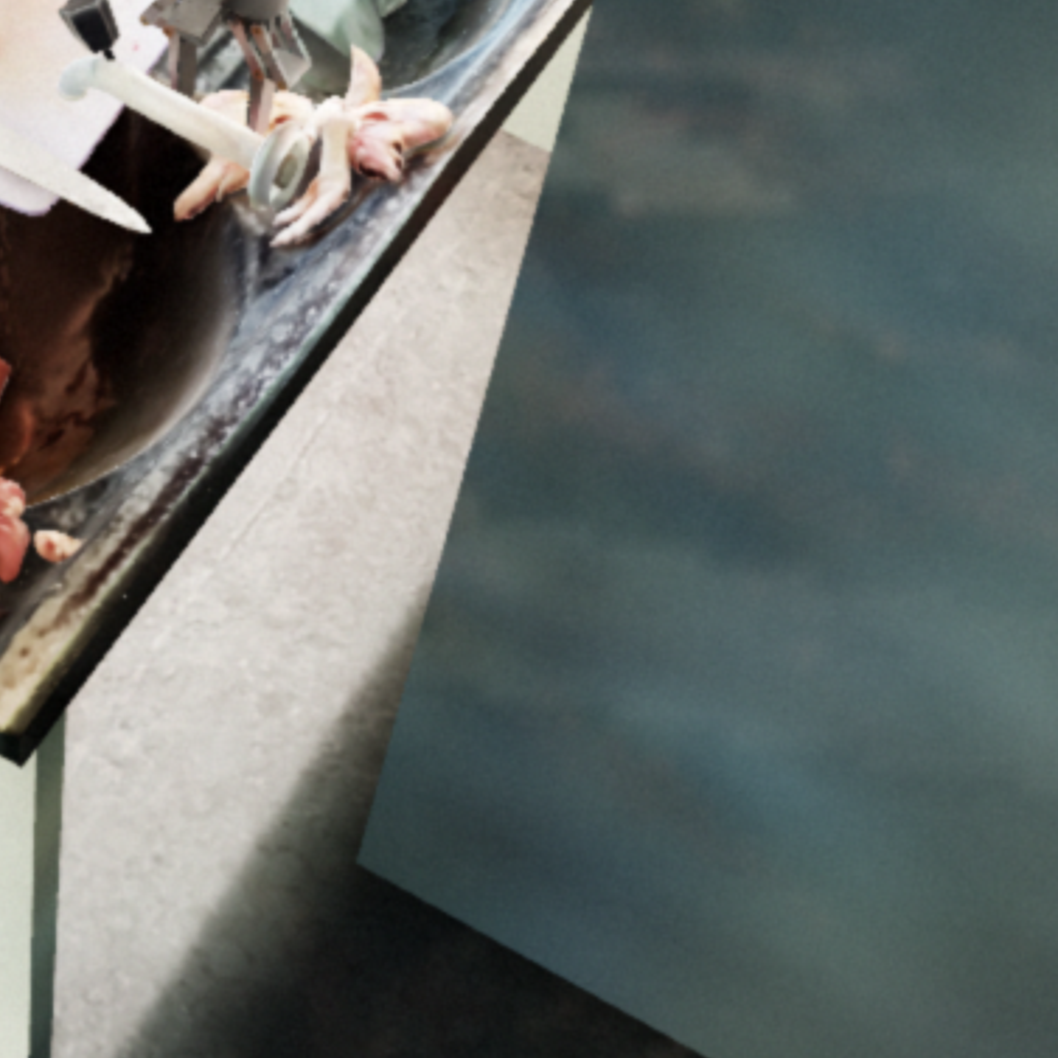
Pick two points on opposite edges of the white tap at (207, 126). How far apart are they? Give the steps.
Real size ≈ 15.4 cm
Opposite edges: (84, 56), (300, 180)
Size in the image = √((300 - 84)² + (180 - 56)²) = 249 px
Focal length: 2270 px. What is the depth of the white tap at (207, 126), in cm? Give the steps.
Depth = focal length × real size / size in the image = 2270 × 15.4 / 249 = 140.4 cm
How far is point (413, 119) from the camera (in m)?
1.69
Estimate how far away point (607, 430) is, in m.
1.64
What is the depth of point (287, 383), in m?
1.58
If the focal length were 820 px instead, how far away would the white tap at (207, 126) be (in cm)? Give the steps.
Depth = focal length × real size / size in the image = 820 × 15.4 / 249 = 50.7 cm
